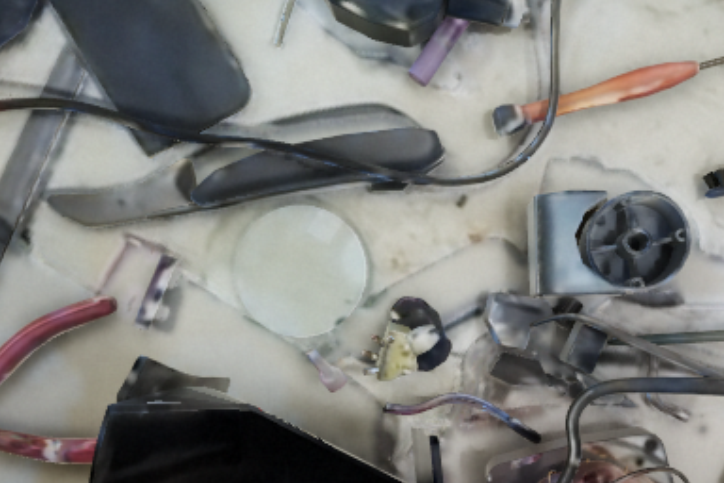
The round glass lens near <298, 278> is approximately 5.9 cm in width.
